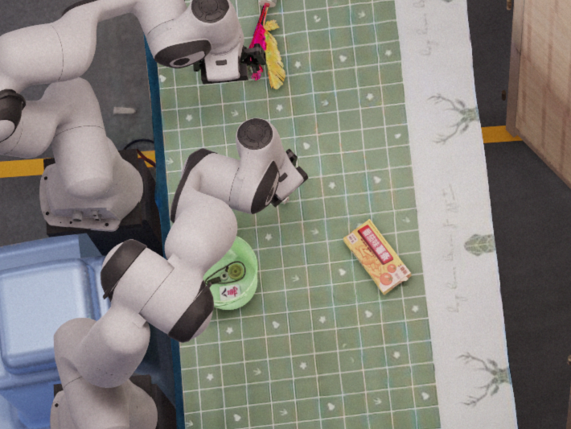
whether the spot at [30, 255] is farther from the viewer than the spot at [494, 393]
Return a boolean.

True

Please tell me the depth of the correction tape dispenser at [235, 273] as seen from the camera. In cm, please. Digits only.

428

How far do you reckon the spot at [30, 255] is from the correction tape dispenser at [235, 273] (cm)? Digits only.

74

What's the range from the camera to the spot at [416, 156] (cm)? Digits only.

433

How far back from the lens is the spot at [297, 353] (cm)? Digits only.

423

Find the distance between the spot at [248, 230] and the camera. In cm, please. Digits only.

432

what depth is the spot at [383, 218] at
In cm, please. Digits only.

430

